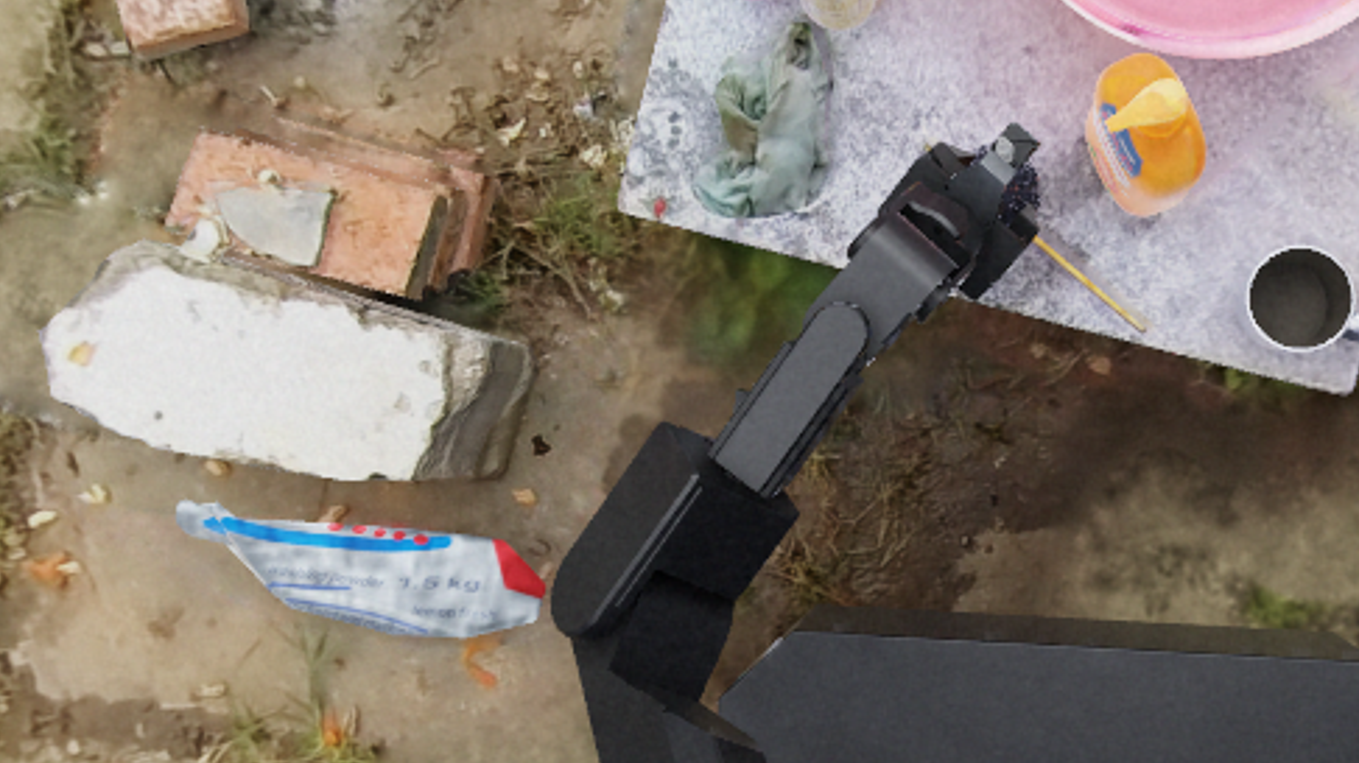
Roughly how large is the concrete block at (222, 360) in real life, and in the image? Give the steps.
True span ≈ 40.3 cm
Endpoints: (58, 315), (486, 434)
Span in pixels = sqrt((486 - 58)^2 + (434 - 315)^2) = 444 px
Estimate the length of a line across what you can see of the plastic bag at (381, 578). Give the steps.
True span ≈ 27.6 cm
Endpoints: (240, 561), (542, 598)
Span in pixels = sqrt((542 - 240)^2 + (598 - 561)^2) = 304 px
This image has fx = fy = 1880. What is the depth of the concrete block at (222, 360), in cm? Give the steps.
Depth = focal length * true span / span in pixels = 1880 * 40.3 / 444 = 170.6 cm
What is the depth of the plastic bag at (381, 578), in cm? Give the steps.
Depth = focal length * true span / span in pixels = 1880 * 27.6 / 304 = 170.7 cm
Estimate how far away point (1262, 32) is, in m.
1.424
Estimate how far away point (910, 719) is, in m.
1.570
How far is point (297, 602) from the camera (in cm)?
177.0
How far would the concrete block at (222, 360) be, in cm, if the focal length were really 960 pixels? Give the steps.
Depth = focal length * true span / span in pixels = 960 * 40.3 / 444 = 87.1 cm
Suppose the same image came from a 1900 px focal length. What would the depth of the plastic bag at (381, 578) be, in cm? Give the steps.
Depth = focal length * true span / span in pixels = 1900 * 27.6 / 304 = 172.5 cm
